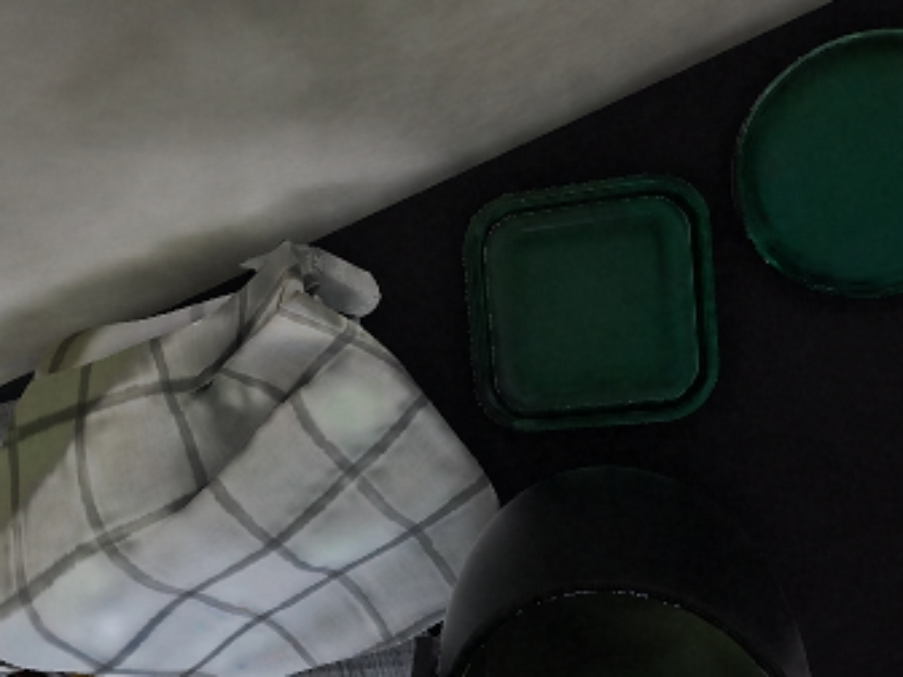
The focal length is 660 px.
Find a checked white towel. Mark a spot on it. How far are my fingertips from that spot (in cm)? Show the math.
Where the fingertips would meet: pixel (450, 668), depth ≈ 19.4 cm
Checked white towel: pixel (200, 476), depth ≈ 23.1 cm
Ahead = object depth - fingertip depth = 23.1 - 19.4 = 3.7 cm
Right of the fingertips ≈ -8.8 cm
Down from the fingertips ≈ -4.9 cm
Straight-line distance = √(ahead² + right² + down²) = √(3.7² + (-8.8)² + (-4.9)²) = 10.7 cm
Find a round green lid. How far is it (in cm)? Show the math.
Pixel: (864, 154)
Edges: (877, 30), (877, 298)
Apparent size = 298 - 30 = 268 px
Actual size ≈ 9.3 cm
Distance from the camera = focal length · actual size / apparent size = 660 · 9.3 / 268 = 22.9 cm
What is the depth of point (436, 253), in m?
0.266
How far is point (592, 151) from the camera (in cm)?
25.2
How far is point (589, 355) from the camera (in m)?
0.253
